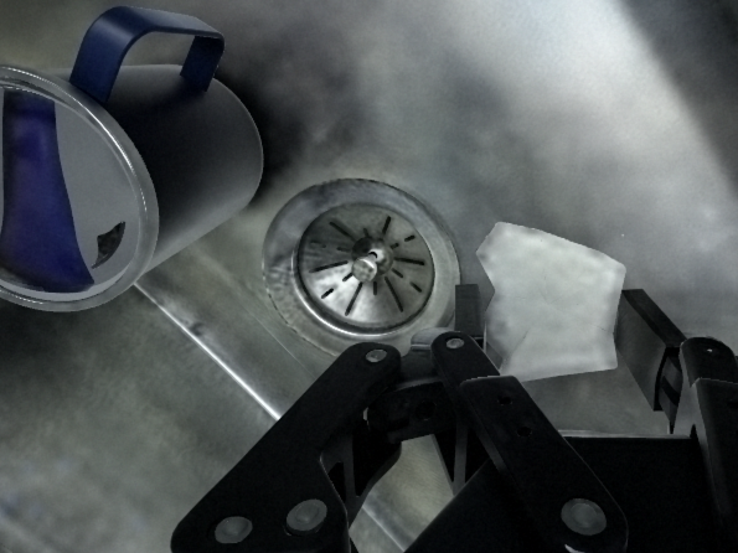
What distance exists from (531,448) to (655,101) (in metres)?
0.220

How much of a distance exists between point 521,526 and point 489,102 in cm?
21.7

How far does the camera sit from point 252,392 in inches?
13.95

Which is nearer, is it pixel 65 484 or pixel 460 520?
pixel 460 520

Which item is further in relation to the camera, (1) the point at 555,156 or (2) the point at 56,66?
(2) the point at 56,66

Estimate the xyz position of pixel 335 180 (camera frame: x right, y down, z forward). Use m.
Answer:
(-0.015, -0.055, 0.284)

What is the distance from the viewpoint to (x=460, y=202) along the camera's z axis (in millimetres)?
271

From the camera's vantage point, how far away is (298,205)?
297 millimetres

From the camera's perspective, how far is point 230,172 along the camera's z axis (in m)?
0.252

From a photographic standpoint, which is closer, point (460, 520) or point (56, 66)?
point (460, 520)

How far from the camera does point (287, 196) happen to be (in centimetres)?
29.6

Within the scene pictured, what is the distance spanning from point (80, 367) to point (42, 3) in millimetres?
189

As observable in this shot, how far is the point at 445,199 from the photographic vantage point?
0.894ft

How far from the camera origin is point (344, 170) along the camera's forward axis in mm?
280

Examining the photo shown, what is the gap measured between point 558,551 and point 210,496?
0.171 feet

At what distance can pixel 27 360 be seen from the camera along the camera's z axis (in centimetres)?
28.4

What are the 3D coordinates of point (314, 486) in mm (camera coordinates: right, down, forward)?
(-7, 32, 84)
